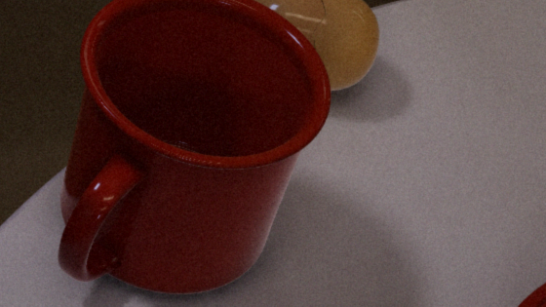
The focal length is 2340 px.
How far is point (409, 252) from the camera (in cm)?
90.7
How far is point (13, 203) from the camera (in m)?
1.876
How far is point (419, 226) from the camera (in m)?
0.918
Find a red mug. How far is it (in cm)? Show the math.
Position in the image: (210, 178)
Edges: (77, 124), (299, 155)
Apparent size = sqrt((299 - 77)^2 + (155 - 124)^2) = 224 px
Actual size: about 8.3 cm
Depth = focal length * actual size / apparent size = 2340 * 8.3 / 224 = 86.7 cm
